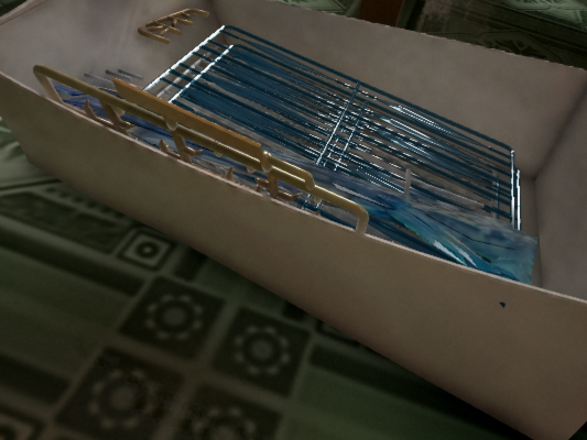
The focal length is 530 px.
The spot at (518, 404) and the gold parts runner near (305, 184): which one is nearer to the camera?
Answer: gold parts runner near (305, 184)
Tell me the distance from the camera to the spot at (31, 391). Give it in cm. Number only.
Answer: 21.9
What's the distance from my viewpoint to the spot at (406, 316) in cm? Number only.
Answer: 22.4
